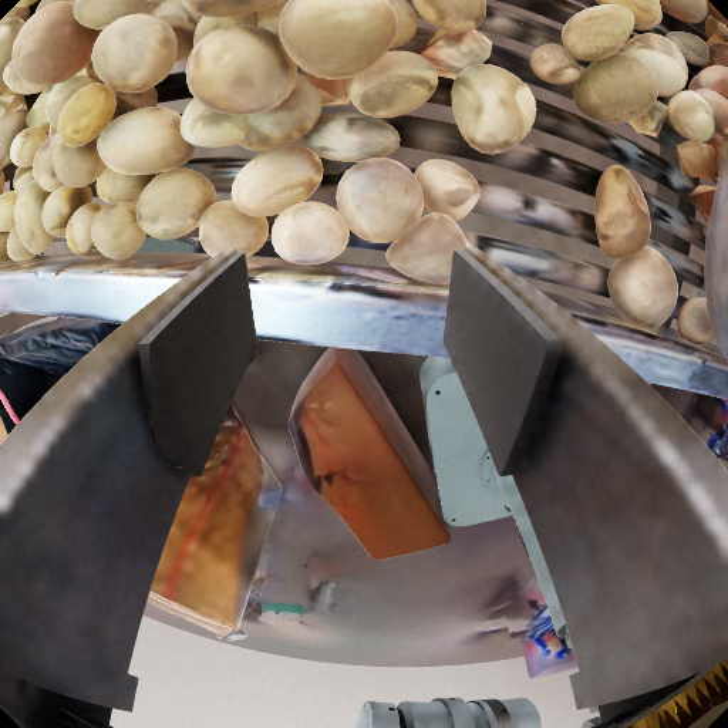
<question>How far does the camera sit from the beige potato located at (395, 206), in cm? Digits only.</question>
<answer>13.7</answer>
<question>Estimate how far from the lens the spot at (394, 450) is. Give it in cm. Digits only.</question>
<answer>89.0</answer>
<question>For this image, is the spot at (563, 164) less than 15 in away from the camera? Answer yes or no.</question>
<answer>Yes.</answer>
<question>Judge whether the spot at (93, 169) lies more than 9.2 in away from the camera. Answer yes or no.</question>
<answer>No.</answer>
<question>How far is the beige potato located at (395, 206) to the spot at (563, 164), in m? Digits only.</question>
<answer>0.115</answer>
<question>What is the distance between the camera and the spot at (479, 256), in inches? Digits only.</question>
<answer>3.0</answer>
